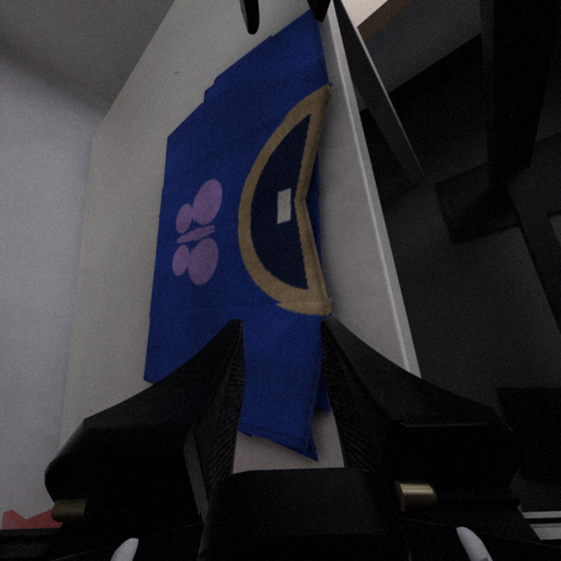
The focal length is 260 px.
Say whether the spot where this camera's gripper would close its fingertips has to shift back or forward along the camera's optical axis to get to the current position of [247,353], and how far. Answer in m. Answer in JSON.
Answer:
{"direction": "forward", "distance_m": 0.060}

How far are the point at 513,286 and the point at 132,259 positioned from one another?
0.867 meters

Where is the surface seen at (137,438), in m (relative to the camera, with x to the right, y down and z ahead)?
(-0.025, 0.027, 0.045)

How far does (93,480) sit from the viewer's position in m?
0.046

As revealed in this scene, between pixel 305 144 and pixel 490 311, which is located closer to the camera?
pixel 305 144

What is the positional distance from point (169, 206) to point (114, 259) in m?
0.180

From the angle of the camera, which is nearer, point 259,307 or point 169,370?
point 259,307

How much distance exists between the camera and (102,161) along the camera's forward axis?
0.537 m

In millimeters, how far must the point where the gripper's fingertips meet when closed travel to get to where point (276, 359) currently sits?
51

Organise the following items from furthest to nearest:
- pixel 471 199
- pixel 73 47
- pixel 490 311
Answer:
pixel 471 199, pixel 490 311, pixel 73 47

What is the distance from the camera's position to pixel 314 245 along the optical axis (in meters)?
0.166

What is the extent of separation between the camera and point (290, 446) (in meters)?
0.158

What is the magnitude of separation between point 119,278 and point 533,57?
24.77 inches

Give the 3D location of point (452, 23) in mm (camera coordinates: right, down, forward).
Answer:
(464, -693, 710)

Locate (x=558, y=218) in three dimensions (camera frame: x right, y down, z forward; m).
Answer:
(0.681, -0.151, 0.644)

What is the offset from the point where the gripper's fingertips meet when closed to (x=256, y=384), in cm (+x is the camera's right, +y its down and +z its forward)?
(-1.8, 4.2, 5.2)

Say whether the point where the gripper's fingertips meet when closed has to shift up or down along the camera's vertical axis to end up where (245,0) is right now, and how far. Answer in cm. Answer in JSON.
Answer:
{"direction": "up", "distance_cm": 17.0}

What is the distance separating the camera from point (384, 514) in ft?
0.083

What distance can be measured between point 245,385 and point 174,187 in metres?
0.235

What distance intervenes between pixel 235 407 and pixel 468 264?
0.857m

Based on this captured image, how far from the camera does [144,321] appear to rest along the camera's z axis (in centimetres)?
31.7

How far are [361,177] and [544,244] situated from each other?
1.914ft

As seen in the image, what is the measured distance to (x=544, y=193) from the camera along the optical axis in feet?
2.159

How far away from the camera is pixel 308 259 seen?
0.166 metres

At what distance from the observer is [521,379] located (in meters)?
0.644

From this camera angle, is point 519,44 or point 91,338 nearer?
point 519,44

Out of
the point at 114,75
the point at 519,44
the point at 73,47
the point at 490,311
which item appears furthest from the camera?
the point at 490,311
